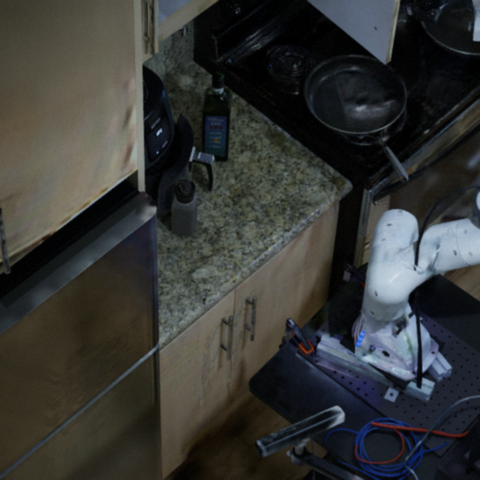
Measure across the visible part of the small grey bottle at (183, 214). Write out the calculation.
Actual size ≈ 6.8 cm
Edge pixels: (171, 214), (197, 214)
Apparent size = 197 - 171 = 26 px
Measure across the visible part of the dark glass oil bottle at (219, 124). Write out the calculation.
Actual size ≈ 7.4 cm
Edge pixels: (201, 123), (230, 125)
Apparent size = sqrt((230 - 201)^2 + (125 - 123)^2) = 29 px
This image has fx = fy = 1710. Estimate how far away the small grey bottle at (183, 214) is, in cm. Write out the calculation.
Distance from the camera = focal length * actual size / apparent size = 1710 * 6.8 / 26 = 447.2 cm
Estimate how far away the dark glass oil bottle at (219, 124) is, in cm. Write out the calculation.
Distance from the camera = focal length * actual size / apparent size = 1710 * 7.4 / 29 = 436.3 cm
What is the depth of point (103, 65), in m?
3.114
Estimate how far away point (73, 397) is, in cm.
367.9
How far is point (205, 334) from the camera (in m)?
4.502
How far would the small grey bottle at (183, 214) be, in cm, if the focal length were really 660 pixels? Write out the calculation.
Distance from the camera = focal length * actual size / apparent size = 660 * 6.8 / 26 = 172.6 cm
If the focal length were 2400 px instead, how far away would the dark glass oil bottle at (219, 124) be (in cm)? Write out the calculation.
Distance from the camera = focal length * actual size / apparent size = 2400 * 7.4 / 29 = 612.4 cm
